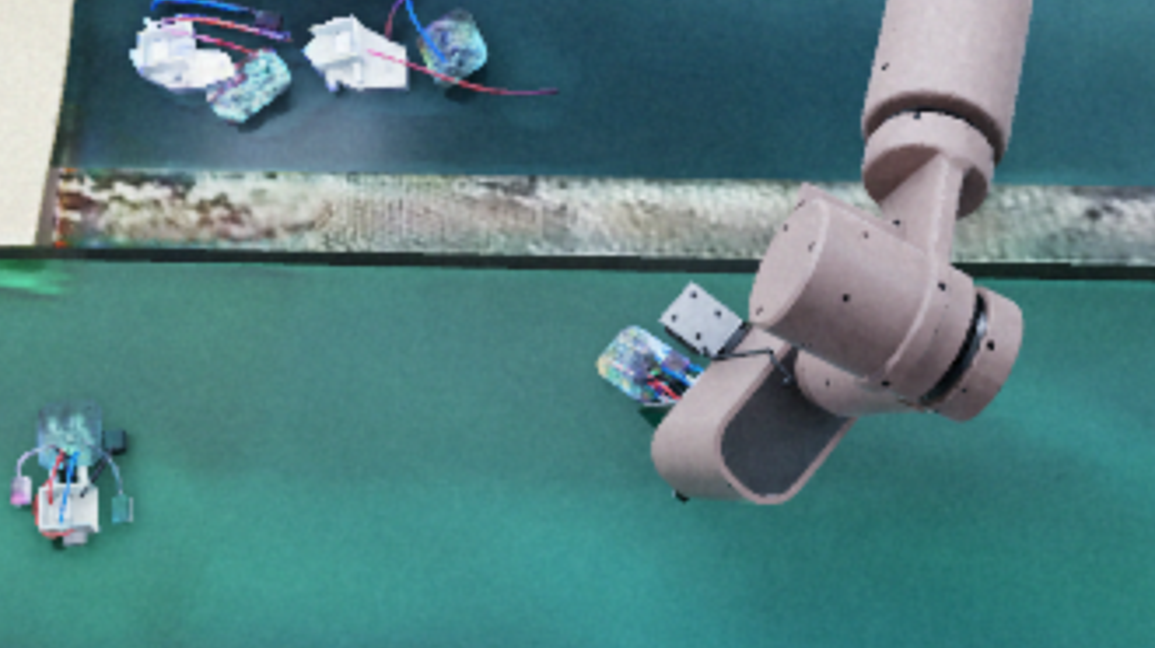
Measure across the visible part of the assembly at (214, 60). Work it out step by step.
Real span ≈ 9.6 cm
Edges: (140, 47), (290, 75)
Apparent span = √((290 - 140)² + (75 - 47)²) = 153 px
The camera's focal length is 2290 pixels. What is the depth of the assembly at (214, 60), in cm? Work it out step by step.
Depth = focal length × real span / apparent span = 2290 × 9.6 / 153 = 143.7 cm
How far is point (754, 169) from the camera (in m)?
1.371
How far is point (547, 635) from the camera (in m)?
1.287
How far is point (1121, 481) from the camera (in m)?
1.313
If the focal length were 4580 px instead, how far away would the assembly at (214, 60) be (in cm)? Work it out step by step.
Depth = focal length × real span / apparent span = 4580 × 9.6 / 153 = 287.4 cm
